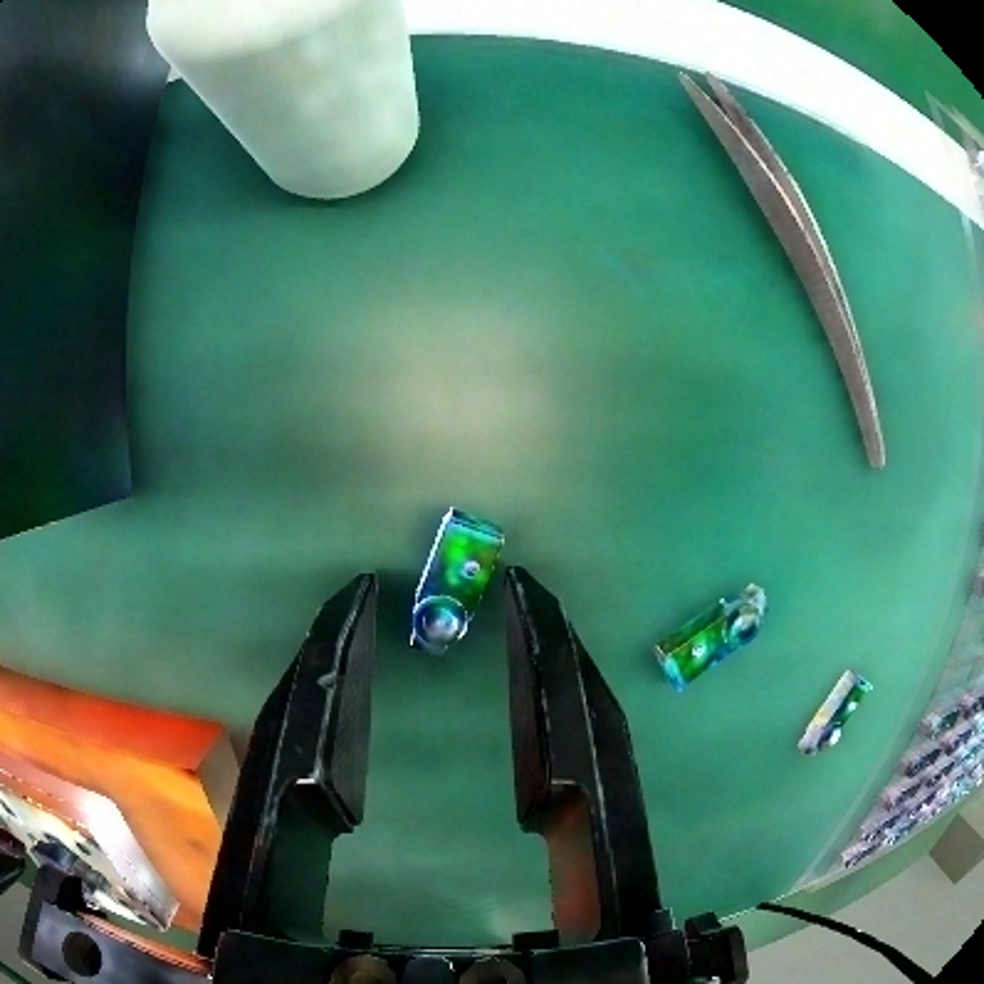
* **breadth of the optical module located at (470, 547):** 14mm
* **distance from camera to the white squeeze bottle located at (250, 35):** 30mm
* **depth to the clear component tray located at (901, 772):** 117mm
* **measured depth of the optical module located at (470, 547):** 95mm
